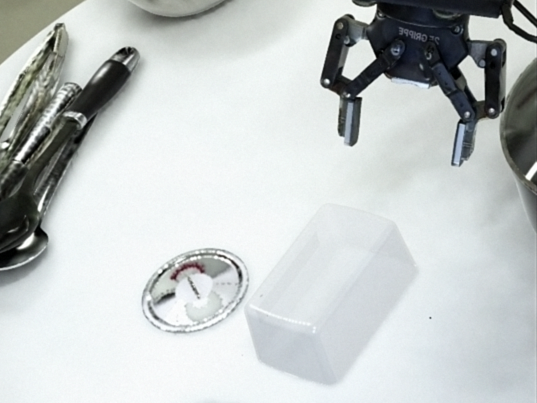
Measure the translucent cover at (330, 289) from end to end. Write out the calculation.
Real size ≈ 15.8 cm
Edge pixels: (274, 369), (383, 216)
Size in the image = sqrt((383 - 274)^2 + (369 - 216)^2) = 188 px
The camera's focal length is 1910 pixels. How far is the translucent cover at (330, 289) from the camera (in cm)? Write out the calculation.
Distance from the camera = focal length * real size / size in the image = 1910 * 15.8 / 188 = 160.5 cm
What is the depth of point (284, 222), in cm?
173.6
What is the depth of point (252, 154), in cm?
181.5
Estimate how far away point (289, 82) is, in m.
1.87
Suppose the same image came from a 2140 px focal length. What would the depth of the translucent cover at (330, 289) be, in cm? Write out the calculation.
Distance from the camera = focal length * real size / size in the image = 2140 * 15.8 / 188 = 179.9 cm
